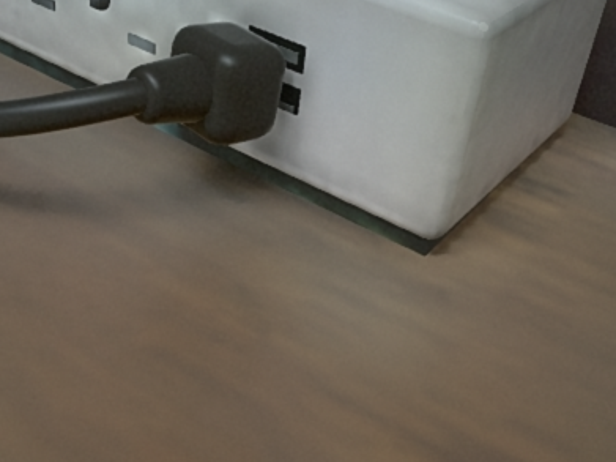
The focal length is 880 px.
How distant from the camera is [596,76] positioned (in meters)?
0.213

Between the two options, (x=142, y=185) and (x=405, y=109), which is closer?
(x=405, y=109)

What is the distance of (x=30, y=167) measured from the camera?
0.178 m

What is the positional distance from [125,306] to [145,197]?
32mm

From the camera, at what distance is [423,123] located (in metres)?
0.152

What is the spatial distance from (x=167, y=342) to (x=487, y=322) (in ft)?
0.180

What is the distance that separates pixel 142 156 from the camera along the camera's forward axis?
185 mm

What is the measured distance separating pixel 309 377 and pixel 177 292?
0.095 feet

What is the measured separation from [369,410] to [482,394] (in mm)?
19

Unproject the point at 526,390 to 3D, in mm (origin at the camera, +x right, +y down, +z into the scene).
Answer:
(35, 25, 142)

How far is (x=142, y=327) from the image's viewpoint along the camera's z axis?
0.473 ft

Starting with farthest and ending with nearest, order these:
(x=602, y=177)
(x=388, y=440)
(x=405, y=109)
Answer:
(x=602, y=177) > (x=405, y=109) > (x=388, y=440)

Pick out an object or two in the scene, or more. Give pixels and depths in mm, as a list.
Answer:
- white power outlet box (336, 11): 152 mm

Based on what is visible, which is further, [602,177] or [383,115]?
[602,177]

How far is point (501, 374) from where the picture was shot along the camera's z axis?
14.4cm

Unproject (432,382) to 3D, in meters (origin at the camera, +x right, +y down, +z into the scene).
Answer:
(0.020, 0.024, 0.141)

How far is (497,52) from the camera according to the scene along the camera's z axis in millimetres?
145

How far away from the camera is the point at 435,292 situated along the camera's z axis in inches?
6.25
